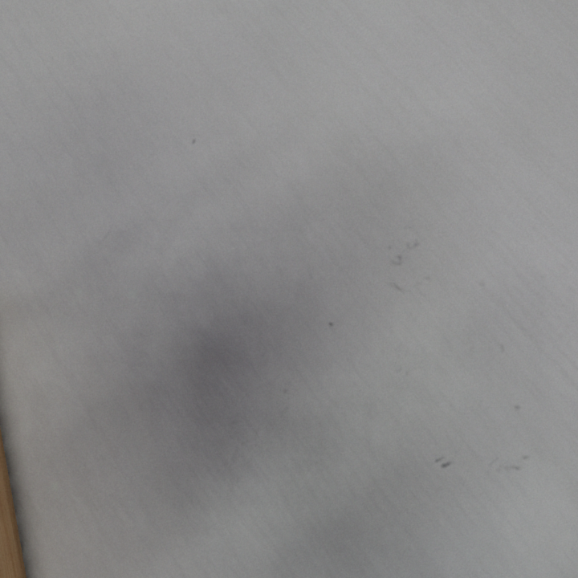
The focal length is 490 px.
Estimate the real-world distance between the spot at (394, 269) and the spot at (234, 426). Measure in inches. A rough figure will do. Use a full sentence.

A straight line from the spot at (394, 269) to the spot at (234, 426) would be 4 inches long.

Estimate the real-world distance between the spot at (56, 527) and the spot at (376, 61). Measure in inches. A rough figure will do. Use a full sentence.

A straight line from the spot at (56, 527) to the spot at (376, 61) would be 10 inches long.

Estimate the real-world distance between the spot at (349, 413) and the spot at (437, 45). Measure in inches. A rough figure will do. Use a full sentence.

A straight line from the spot at (349, 413) to the spot at (437, 45) would be 7 inches long.

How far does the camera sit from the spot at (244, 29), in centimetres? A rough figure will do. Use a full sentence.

Seen from the camera, the spot at (244, 29) lies at a depth of 25 centimetres.

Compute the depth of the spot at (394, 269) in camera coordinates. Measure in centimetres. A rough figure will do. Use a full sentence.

The spot at (394, 269) lies at roughly 22 centimetres from the camera.

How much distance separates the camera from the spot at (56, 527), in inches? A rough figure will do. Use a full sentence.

From the viewpoint of this photo, the spot at (56, 527) is 8 inches away.

